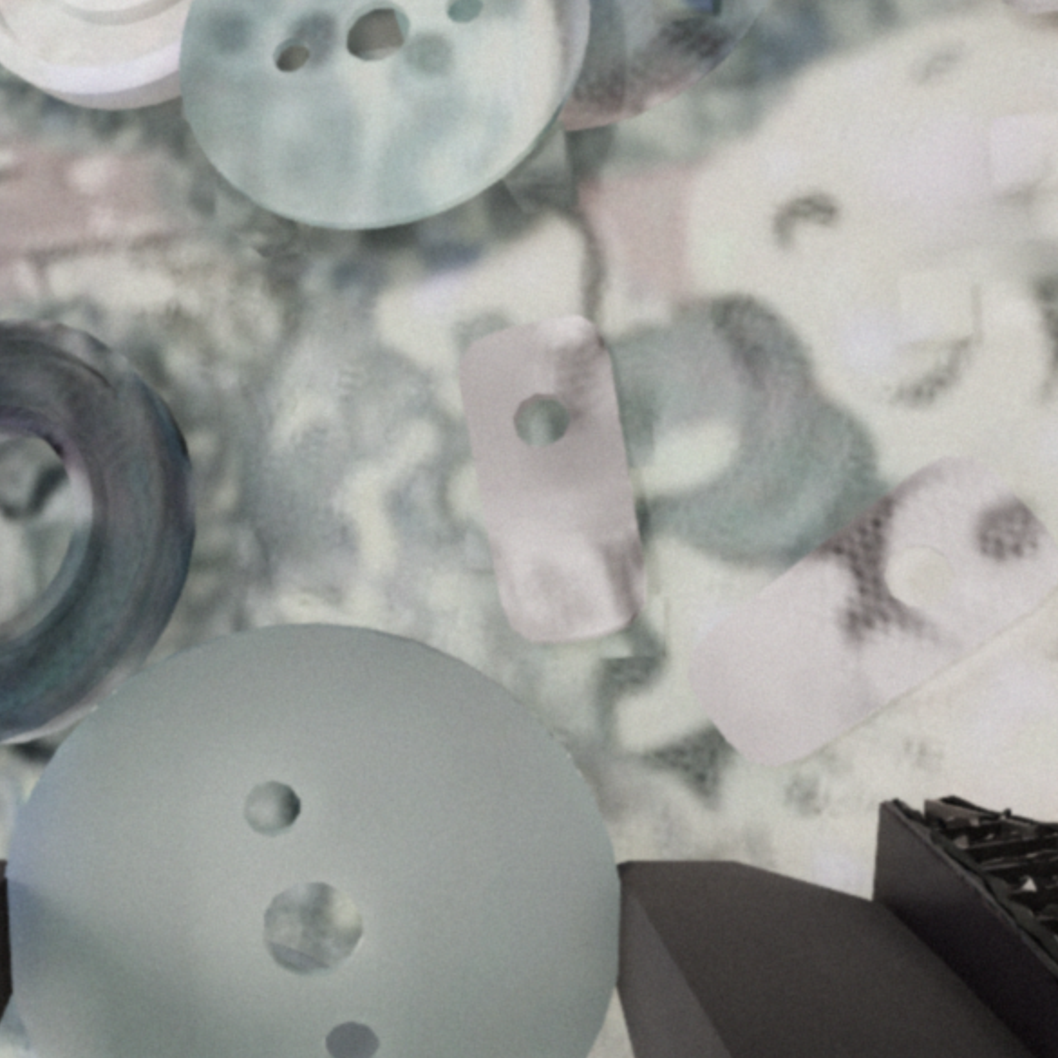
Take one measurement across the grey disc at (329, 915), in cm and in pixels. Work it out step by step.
Actual size ≈ 4.4 cm
Edge pixels: (11, 939), (620, 894)
Size in the image = sqrt((620 - 11)^2 + (939 - 894)^2) = 611 px
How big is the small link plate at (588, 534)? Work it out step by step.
Actual size ≈ 3.4 cm
Edge pixels: (525, 323), (584, 639)
Size in the image = sqrt((584 - 525)^2 + (639 - 323)^2) = 321 px
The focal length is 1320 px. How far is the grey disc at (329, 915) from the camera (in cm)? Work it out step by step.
Depth = focal length * actual size / size in the image = 1320 * 4.4 / 611 = 9.5 cm
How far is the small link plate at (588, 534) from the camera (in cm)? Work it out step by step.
Depth = focal length * actual size / size in the image = 1320 * 3.4 / 321 = 14.0 cm
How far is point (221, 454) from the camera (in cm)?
15.0
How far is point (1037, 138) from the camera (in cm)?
12.1
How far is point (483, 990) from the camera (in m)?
0.10
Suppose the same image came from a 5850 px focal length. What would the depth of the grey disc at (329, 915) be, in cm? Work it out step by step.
Depth = focal length * actual size / size in the image = 5850 * 4.4 / 611 = 42.1 cm
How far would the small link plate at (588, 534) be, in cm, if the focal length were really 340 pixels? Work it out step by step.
Depth = focal length * actual size / size in the image = 340 * 3.4 / 321 = 3.6 cm
